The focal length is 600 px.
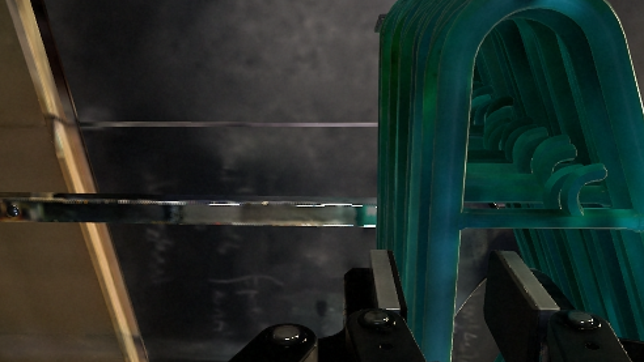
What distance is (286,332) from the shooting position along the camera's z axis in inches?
4.49

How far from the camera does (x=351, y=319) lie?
4.71 inches

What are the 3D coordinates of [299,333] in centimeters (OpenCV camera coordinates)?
(-0.4, 3.0, 11.5)

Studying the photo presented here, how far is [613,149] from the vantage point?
15.6cm

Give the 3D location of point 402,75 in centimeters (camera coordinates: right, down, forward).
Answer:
(2.9, -3.8, 21.7)

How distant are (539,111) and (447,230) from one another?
0.286 feet

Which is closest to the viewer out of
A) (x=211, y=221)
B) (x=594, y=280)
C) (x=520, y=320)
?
(x=520, y=320)

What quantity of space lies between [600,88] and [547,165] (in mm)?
30

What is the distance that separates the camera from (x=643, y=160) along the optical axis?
149 millimetres

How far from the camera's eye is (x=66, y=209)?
2.003ft

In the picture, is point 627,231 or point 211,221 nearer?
point 627,231

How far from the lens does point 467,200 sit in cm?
17.7

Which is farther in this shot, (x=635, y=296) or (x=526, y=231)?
(x=526, y=231)

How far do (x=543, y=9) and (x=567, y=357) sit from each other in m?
0.085

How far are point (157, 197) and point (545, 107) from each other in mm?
474

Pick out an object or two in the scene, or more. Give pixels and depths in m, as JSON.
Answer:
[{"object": "clothes rack", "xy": [15, 205], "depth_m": 0.610}, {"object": "teal hanger", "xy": [453, 141], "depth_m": 0.149}]

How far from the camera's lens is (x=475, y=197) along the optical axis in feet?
0.580

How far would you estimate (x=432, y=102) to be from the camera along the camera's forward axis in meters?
0.154
